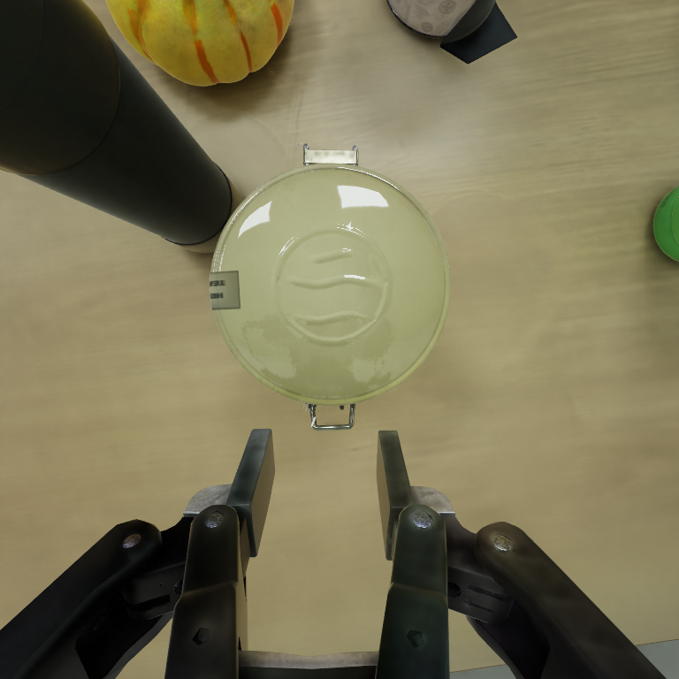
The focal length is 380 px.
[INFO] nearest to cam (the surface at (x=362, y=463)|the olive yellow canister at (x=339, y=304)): olive yellow canister at (x=339, y=304)
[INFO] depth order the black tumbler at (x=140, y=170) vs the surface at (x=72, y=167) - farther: black tumbler at (x=140, y=170)
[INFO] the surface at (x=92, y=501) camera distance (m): 0.321
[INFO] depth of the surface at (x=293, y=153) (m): 0.301
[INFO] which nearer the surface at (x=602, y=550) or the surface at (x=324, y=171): surface at (x=324, y=171)
